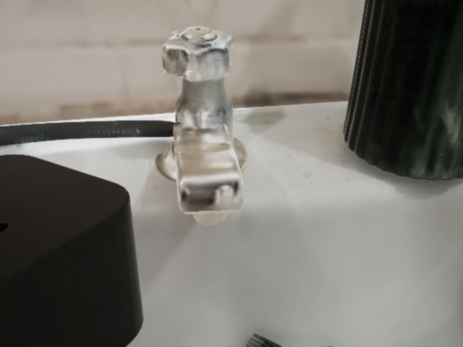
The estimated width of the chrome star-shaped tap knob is 3.5 cm.
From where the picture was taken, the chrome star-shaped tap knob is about 21.0 cm away.
